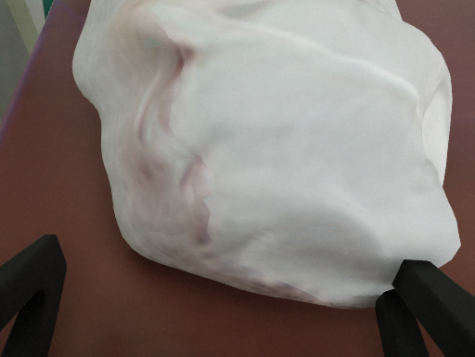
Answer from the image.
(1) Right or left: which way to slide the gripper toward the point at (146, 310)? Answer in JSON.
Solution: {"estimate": "left"}
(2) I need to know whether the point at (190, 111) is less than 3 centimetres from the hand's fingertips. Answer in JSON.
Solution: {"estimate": false}
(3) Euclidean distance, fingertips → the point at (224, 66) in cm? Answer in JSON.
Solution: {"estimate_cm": 5.1}
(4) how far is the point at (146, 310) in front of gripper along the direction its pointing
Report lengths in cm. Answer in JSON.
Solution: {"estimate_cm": 0.6}
